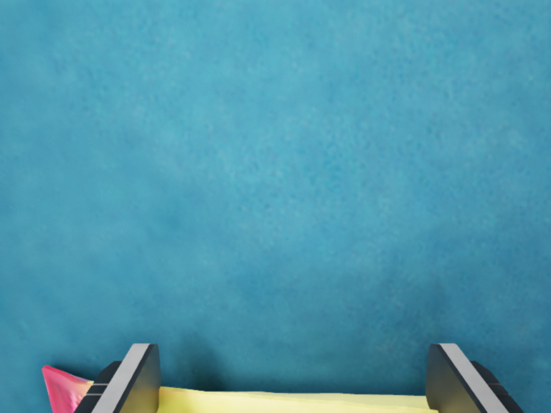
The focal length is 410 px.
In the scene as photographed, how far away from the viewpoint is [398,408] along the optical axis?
122mm

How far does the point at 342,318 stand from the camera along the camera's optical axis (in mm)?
149

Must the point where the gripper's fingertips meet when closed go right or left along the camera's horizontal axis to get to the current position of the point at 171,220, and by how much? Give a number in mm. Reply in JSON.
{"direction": "left", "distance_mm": 42}

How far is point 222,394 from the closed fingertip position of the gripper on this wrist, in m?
0.025

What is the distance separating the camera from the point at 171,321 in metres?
0.149

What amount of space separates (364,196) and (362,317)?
46 millimetres

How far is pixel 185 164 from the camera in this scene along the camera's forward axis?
136mm

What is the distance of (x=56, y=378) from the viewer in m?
0.143

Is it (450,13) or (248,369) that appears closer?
(450,13)

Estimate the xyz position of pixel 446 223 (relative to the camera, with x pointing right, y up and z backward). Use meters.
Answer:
(0.059, -0.006, -0.141)

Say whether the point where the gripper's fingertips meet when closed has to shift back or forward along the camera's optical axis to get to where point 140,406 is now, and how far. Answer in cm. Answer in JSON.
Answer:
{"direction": "back", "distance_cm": 2.4}

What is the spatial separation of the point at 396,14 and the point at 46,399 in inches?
7.33

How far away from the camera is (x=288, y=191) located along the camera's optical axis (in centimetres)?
13.8

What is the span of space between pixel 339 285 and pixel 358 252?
0.046 ft

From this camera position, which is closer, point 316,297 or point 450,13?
point 450,13

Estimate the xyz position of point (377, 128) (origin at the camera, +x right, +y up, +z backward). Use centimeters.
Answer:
(3.3, 2.6, -13.4)

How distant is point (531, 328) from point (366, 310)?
0.062 meters

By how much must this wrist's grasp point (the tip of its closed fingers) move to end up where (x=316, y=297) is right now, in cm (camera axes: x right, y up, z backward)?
(0.9, 1.7, -1.1)

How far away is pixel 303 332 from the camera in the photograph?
0.494ft

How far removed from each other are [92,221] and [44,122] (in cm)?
3.6

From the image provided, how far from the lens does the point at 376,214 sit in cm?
14.0

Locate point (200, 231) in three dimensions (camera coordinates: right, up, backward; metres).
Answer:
(-0.026, -0.009, -0.142)

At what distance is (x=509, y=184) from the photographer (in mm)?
138

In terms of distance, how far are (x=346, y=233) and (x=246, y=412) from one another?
6.6 centimetres
